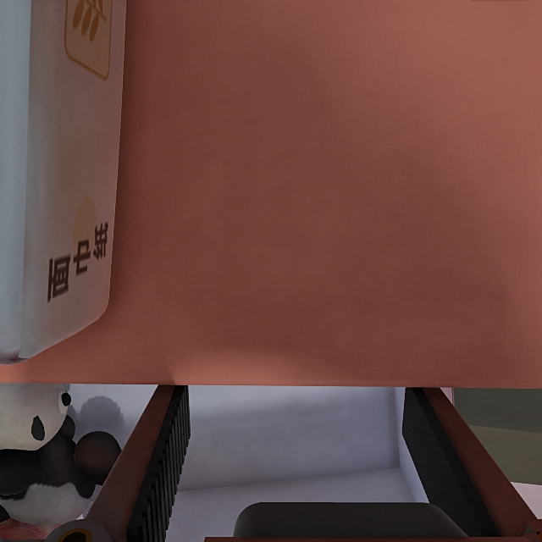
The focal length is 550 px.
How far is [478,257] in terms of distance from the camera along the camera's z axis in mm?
147

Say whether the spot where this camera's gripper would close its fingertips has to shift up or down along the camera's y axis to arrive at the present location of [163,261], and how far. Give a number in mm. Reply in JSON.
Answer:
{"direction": "up", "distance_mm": 42}

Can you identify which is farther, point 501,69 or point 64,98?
point 501,69

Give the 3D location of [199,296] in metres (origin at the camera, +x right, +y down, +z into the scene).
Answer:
(-0.020, 0.007, 0.150)

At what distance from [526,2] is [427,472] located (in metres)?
0.124

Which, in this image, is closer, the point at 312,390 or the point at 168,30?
the point at 168,30

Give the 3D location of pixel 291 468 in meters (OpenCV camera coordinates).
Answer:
(0.013, 0.128, 0.354)

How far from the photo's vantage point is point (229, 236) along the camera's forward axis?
0.485ft

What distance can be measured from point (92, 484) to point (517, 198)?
0.972 ft

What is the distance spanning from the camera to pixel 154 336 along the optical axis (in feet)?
0.500

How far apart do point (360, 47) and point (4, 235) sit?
0.097 meters

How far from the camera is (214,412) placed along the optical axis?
34.6 cm

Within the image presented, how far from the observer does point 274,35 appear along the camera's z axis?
14.0 centimetres

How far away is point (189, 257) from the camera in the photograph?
0.149m

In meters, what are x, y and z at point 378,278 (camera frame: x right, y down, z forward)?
(0.029, 0.002, 0.148)

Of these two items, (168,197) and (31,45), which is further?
(168,197)

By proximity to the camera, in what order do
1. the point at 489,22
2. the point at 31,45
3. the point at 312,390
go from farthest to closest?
1. the point at 312,390
2. the point at 489,22
3. the point at 31,45

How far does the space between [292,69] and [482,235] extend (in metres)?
0.067

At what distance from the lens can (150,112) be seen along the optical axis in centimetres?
14.4

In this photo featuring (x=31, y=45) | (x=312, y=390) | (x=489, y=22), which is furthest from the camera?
(x=312, y=390)

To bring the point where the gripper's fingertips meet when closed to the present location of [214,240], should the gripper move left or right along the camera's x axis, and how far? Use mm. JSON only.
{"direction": "left", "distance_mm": 23}

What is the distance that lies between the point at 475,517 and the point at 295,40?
119 mm

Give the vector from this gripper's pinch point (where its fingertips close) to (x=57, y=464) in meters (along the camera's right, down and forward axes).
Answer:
(-0.131, 0.072, 0.135)

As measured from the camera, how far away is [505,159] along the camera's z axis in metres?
0.143

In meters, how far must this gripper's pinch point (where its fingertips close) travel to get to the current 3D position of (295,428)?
0.183

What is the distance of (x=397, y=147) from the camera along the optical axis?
5.65 inches

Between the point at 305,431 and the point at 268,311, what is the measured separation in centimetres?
22.1
